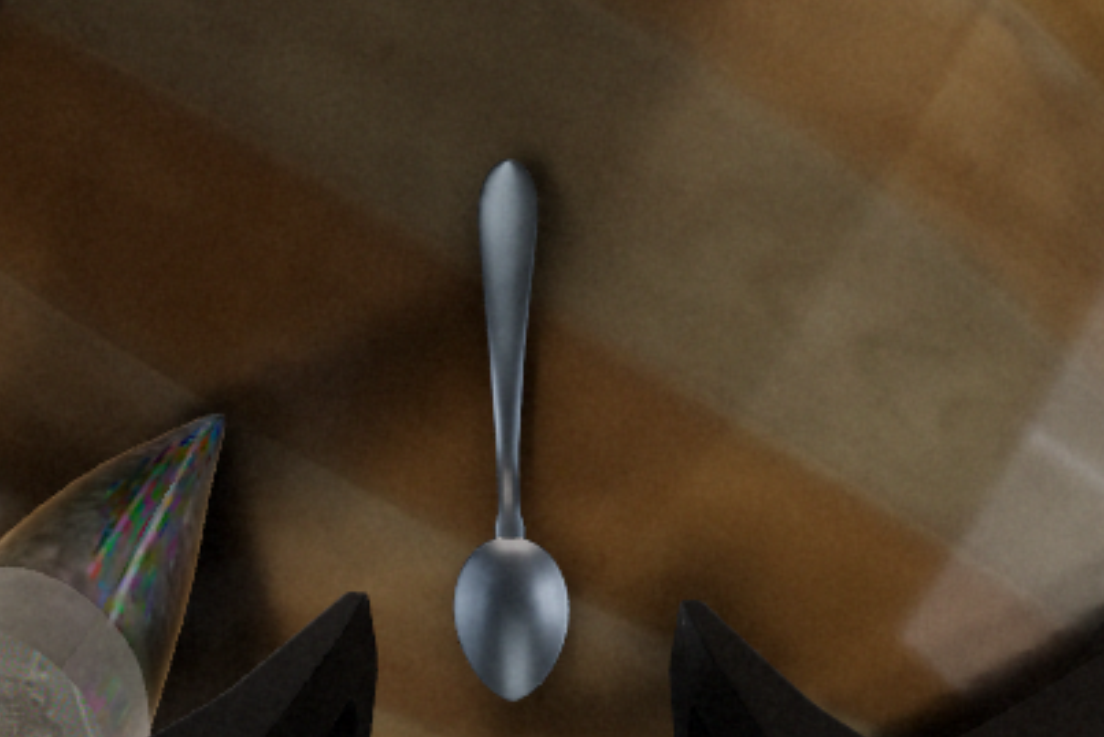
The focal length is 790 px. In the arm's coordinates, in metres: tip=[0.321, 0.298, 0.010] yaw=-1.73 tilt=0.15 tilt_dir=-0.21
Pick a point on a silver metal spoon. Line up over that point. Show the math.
Silver metal spoon: pixel (499, 642)
Where the gripper would land: (528, 414)
Offset right in the picture ≈ -0.007 m
Offset up in the picture ≈ -0.062 m
Picture right, in the arm's axes = (cos(yaw), sin(yaw)) = (cos(-1.73), sin(-1.73)) = (-0.159, -0.987)
Picture up, in the arm's axes = (-sin(yaw), cos(yaw)) = (0.987, -0.159)
Move = offset right × picture right + offset up × picture up = -0.007 × (-0.159, -0.987) + (-0.062) × (0.987, -0.159) = (-0.060, 0.017) m
New position = tip + move = (0.321, 0.298) + (-0.060, 0.017) = (0.261, 0.315) m
Distance to move = √((-0.060)² + 0.017²) = 0.062 m
Lined up before moving (within 0.02 m)? 0.062 ≥ 0.02, so no
